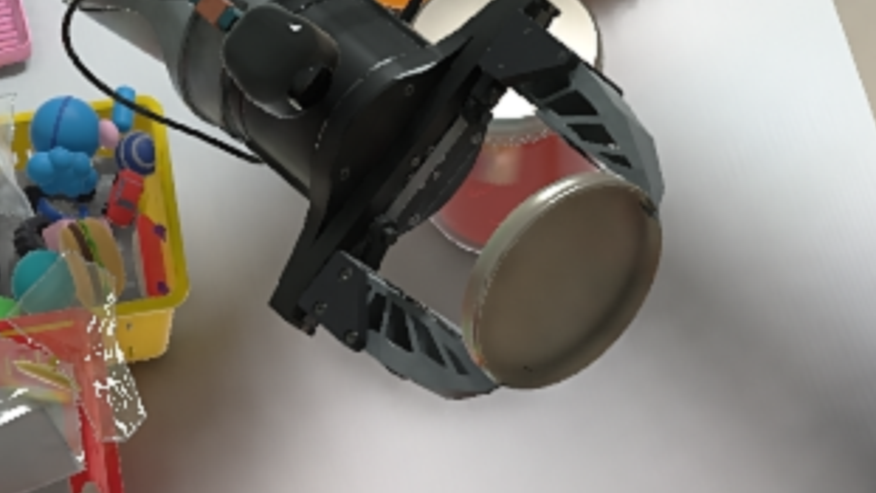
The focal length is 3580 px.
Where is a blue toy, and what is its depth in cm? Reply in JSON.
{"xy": [71, 133], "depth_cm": 152.9}
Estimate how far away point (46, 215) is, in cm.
152.8
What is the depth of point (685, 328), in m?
1.55
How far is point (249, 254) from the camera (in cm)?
157.9
